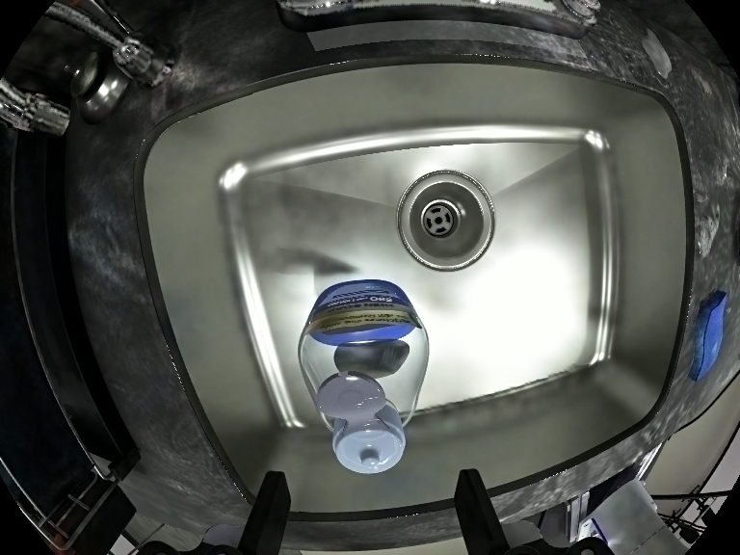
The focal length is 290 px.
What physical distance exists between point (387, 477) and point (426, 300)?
0.220m

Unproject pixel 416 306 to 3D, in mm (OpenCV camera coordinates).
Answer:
(55, 35, 335)

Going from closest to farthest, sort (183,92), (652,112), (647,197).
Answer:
1. (183,92)
2. (652,112)
3. (647,197)

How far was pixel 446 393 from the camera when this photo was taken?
355 millimetres

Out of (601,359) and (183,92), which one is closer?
(183,92)

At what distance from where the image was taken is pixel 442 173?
0.308 metres

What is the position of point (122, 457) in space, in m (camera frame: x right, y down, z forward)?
(-0.262, 0.191, 0.183)

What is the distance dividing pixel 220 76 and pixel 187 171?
0.386ft

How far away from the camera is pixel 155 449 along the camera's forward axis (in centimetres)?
21.1

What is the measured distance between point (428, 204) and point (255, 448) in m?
0.366

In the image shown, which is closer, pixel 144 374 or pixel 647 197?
pixel 144 374

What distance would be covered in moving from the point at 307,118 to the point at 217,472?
14.00 inches

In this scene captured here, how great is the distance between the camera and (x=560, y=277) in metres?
0.327

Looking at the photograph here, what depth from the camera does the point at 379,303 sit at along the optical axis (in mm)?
241

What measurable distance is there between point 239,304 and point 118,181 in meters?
0.194

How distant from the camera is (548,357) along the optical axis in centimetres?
34.9

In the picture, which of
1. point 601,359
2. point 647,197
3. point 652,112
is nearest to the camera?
point 652,112

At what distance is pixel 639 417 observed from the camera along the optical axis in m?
0.236

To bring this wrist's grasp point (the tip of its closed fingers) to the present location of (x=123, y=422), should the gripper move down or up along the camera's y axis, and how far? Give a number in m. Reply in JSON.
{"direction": "down", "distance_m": 0.078}

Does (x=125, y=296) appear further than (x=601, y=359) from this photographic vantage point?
No

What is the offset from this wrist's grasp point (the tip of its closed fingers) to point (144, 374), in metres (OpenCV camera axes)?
(-0.202, 0.006, 0.097)

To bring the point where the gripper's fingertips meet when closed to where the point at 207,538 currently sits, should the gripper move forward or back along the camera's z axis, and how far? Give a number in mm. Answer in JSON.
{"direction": "back", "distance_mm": 43}

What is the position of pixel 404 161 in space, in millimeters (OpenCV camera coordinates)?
(38, -128, 300)

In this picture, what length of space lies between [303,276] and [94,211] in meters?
0.233

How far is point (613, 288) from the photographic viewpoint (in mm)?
320

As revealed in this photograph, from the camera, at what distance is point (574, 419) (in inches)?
11.41

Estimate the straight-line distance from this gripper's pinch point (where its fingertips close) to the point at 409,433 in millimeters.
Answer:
291
